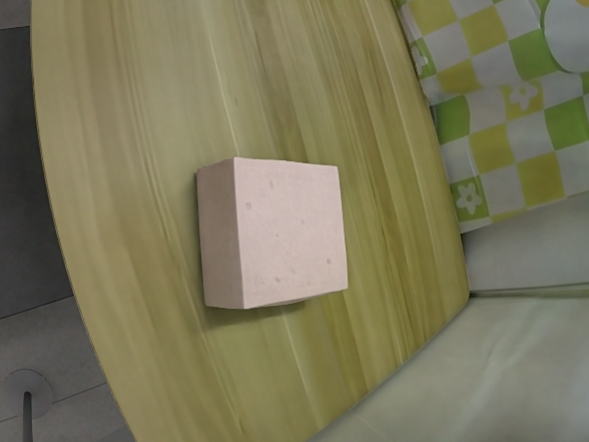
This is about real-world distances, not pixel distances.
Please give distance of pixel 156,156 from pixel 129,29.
roughly 13.1 centimeters
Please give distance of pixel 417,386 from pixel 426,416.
roughly 6.2 centimeters
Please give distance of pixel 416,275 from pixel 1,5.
roughly 128.2 centimeters
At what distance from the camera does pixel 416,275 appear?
roughly 54.5 centimeters
